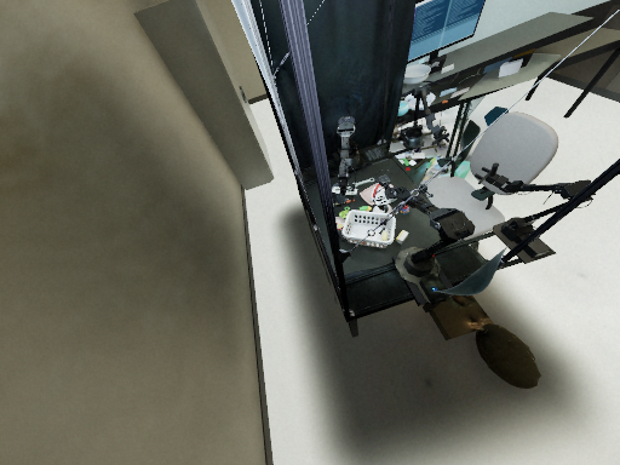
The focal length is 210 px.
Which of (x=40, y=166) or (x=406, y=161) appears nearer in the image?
(x=40, y=166)

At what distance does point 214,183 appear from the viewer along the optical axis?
78.32 inches

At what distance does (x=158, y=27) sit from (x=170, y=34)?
0.08 meters

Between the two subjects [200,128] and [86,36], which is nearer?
[86,36]

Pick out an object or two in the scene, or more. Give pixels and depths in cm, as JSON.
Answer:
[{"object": "white basket", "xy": [356, 231], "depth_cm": 129.3}]

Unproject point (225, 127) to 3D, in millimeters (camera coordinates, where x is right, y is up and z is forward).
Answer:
(-908, 1130, 2232)

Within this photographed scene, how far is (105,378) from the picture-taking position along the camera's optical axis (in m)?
0.63

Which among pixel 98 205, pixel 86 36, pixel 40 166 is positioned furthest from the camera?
pixel 86 36

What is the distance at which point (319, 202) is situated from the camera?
4.935 feet

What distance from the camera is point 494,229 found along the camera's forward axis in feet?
3.62

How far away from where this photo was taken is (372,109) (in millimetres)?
1486

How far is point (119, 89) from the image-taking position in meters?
1.12

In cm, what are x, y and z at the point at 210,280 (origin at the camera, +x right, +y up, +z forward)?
(-65.3, -31.3, 135.3)

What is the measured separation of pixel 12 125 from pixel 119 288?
572mm

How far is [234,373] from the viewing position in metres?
1.27

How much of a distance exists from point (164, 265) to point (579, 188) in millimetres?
1734

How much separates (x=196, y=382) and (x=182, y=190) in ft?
3.65

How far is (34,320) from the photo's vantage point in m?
0.52
